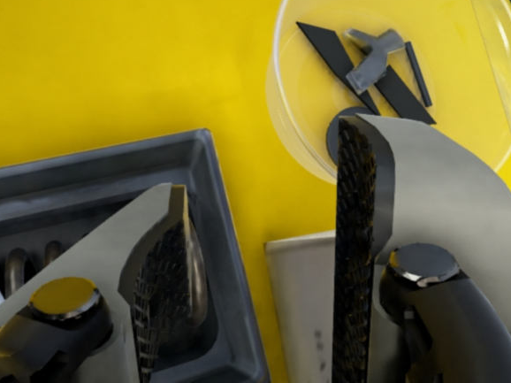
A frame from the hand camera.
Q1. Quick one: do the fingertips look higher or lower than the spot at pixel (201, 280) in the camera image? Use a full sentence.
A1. In the camera image, the fingertips appear higher than the spot at pixel (201, 280).

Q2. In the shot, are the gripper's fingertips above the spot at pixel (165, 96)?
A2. No.

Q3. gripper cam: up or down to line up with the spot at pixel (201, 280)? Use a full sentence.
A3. Shift down, then it points at the spot at pixel (201, 280).

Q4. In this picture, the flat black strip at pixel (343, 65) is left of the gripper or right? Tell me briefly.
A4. I'm going with right.

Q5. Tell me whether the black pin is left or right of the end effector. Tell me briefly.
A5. Pretty sure it's right.

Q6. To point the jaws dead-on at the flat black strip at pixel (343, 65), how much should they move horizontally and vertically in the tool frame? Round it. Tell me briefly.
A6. Move 1 in right and 2 in down.

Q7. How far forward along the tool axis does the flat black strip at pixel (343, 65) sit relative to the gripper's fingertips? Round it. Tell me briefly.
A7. Around 10 in to go.

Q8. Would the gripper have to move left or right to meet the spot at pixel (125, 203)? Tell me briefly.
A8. left

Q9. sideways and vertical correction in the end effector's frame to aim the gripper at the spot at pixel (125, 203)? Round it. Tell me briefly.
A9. The gripper should go 3 in left and 4 in down.

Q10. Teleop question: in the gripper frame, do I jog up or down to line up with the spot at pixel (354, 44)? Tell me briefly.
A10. It's down.

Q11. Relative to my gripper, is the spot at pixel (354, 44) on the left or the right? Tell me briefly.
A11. I'd say right.

